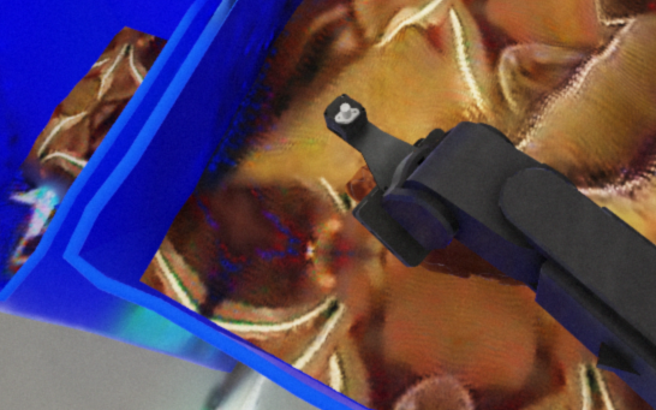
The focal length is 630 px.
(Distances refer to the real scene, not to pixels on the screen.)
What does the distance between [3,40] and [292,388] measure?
0.965 meters

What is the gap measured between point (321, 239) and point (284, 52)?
0.226 meters

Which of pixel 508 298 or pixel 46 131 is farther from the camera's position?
pixel 46 131

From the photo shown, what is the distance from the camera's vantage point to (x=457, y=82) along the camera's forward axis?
0.675 metres

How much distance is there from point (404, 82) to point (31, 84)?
0.853m

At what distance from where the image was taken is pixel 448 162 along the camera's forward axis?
0.407 meters

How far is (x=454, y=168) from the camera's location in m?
0.404

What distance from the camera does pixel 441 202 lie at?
1.336ft

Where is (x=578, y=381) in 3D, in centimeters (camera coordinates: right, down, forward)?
(22.4, 15.8, 55.5)

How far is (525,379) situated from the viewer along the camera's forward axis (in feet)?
1.844

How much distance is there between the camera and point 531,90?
0.659m

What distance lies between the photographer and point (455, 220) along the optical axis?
0.410 meters

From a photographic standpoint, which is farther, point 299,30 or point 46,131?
point 46,131

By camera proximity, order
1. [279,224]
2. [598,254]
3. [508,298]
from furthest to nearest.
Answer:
1. [279,224]
2. [508,298]
3. [598,254]

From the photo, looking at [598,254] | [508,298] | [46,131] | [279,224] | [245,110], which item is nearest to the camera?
[598,254]

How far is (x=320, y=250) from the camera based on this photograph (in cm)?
63.0

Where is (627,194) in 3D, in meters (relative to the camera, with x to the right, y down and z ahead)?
(0.297, -0.011, 0.611)

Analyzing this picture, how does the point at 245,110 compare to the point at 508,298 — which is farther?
the point at 245,110

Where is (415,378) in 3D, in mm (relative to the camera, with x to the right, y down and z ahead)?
(79, 155, 568)

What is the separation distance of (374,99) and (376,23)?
9.7cm

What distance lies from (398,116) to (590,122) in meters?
0.200

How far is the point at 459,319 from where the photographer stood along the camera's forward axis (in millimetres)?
587

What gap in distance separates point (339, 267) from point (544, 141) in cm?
24.7
